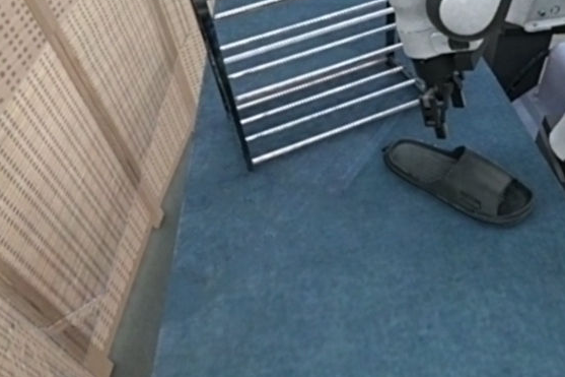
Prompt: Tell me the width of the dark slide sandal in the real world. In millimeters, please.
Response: Roughly 108 mm

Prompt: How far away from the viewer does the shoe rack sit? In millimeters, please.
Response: Roughly 794 mm

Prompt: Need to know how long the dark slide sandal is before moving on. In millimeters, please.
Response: Roughly 272 mm

